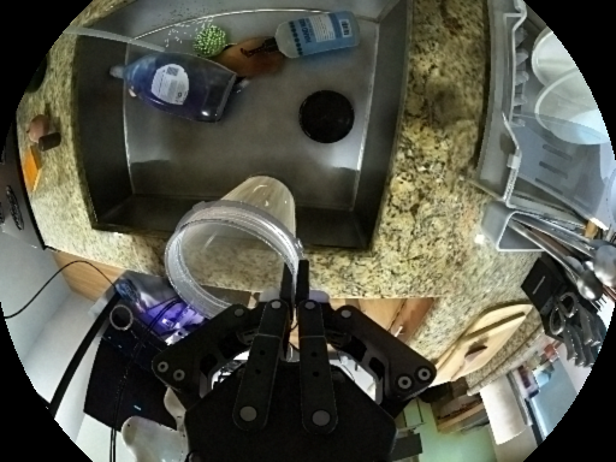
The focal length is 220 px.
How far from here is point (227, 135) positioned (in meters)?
0.363

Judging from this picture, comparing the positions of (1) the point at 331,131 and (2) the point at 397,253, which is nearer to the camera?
(2) the point at 397,253

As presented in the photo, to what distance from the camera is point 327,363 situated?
7.3 cm

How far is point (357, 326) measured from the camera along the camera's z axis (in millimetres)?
93

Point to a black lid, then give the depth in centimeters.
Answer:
(326, 117), 34.5 centimeters

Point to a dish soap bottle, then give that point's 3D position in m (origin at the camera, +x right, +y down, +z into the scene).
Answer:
[185,96], at (-0.201, -0.220, 0.271)

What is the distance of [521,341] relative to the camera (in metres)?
0.420

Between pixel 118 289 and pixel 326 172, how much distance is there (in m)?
0.732

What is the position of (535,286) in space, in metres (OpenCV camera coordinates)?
(0.557, 0.137, 0.307)

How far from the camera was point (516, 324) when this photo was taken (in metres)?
0.409

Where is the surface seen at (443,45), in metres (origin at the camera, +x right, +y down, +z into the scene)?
(0.161, -0.221, 0.155)

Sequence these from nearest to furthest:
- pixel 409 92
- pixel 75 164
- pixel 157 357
1. pixel 157 357
2. pixel 409 92
3. pixel 75 164

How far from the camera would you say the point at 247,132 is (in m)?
0.362

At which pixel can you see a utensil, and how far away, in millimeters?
[539,227], 164 millimeters

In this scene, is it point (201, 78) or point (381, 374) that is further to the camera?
point (201, 78)

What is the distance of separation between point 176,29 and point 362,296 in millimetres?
622

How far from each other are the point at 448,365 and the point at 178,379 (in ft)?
2.361

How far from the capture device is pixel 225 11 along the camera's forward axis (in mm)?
227

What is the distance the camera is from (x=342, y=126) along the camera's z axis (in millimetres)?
353

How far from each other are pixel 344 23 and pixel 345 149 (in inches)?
8.91
